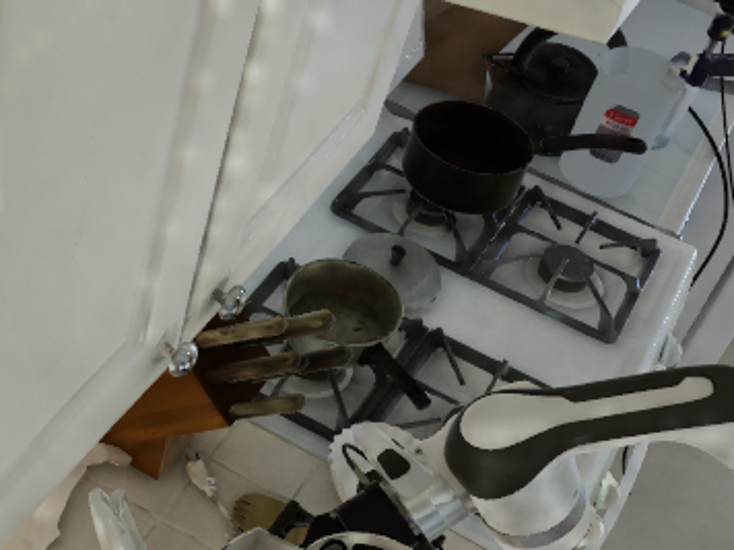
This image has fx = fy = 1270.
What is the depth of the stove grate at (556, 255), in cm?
186.9
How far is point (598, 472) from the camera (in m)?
1.659
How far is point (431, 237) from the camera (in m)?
1.946
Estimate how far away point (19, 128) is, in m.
0.550
